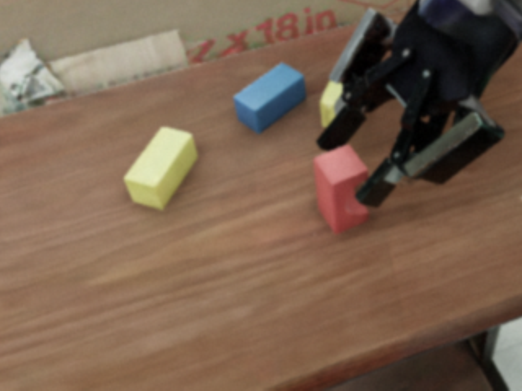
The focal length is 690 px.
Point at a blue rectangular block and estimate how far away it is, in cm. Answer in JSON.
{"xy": [250, 108], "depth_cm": 58.2}
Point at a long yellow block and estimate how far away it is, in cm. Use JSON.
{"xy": [163, 165], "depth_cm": 54.1}
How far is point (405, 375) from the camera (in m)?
1.162
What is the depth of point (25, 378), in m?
0.456
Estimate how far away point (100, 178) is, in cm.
57.5
